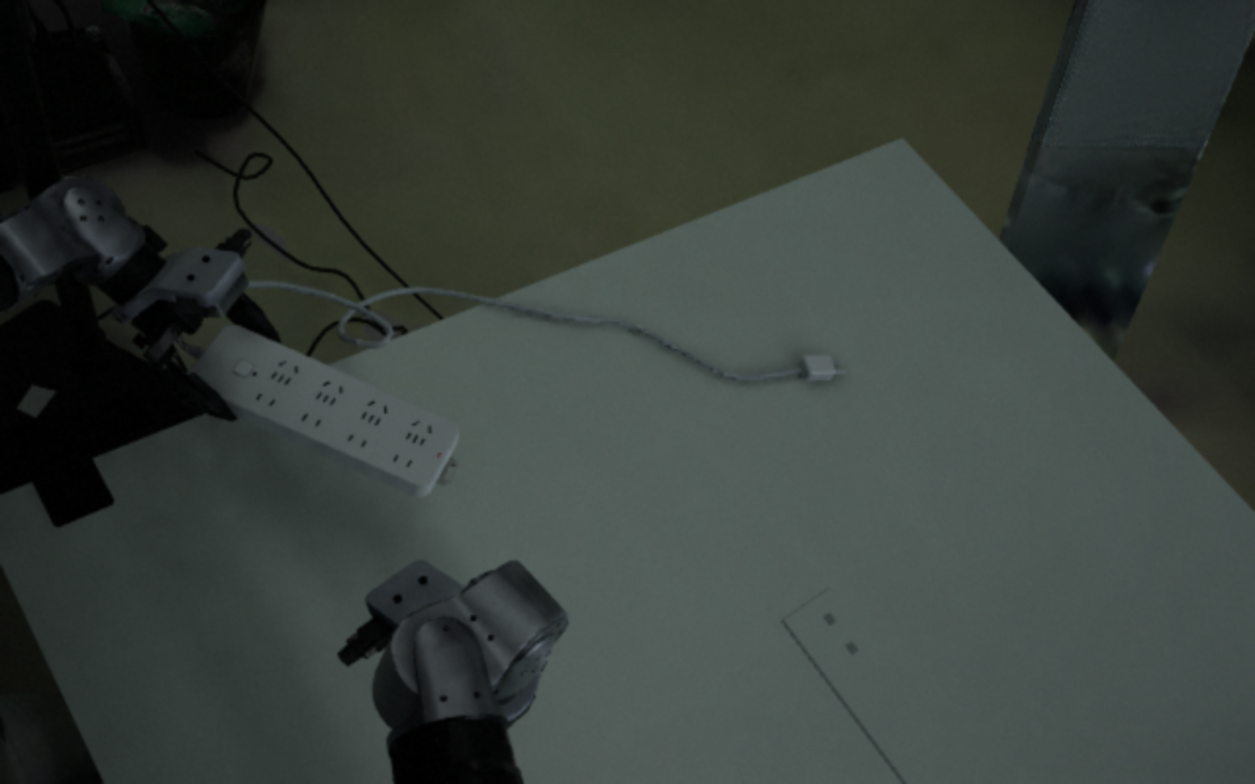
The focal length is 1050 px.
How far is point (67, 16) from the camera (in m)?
1.09
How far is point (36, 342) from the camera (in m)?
1.53
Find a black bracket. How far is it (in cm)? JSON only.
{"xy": [55, 455], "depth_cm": 88.8}
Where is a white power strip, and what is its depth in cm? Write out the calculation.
Location: (283, 389)
Opposite edges: (186, 348), (458, 470)
Span in the image = √((458 - 186)² + (470 - 348)²) = 298 px
Real span ≈ 23.9 cm
Distance from the camera = focal length × real span / span in the image = 1050 × 23.9 / 298 = 84.2 cm
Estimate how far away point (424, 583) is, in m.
0.66
